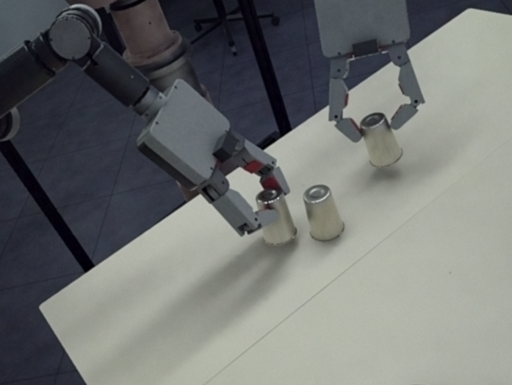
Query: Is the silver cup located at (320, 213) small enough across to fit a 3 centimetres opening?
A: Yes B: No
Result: B
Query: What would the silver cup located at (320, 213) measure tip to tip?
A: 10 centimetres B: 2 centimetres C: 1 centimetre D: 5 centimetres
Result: A
